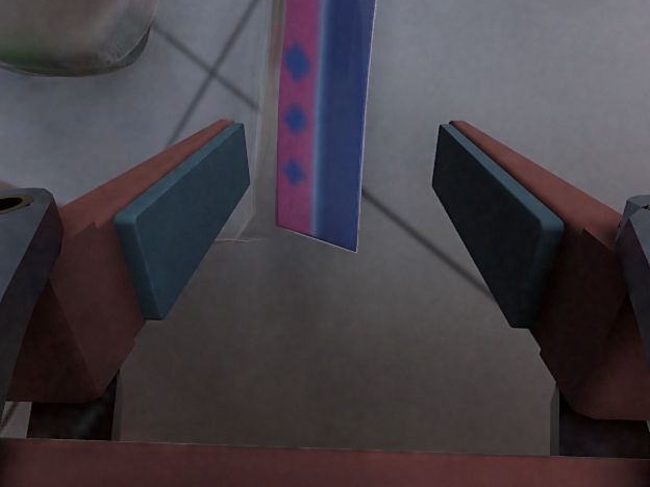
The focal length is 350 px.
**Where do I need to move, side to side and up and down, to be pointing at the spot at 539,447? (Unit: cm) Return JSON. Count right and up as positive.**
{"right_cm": 13, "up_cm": -21}

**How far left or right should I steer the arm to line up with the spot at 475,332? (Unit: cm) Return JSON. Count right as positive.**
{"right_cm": 8}

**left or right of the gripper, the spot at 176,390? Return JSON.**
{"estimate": "left"}

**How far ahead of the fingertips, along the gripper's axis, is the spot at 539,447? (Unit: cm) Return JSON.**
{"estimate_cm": 3}

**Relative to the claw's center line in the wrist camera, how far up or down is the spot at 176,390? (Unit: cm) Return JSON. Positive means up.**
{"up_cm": -21}

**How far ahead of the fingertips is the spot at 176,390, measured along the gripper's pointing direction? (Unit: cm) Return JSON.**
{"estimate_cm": 7}

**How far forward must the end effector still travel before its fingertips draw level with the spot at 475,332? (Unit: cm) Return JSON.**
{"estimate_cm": 6}

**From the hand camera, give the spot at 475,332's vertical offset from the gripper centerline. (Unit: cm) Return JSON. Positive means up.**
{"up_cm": -13}

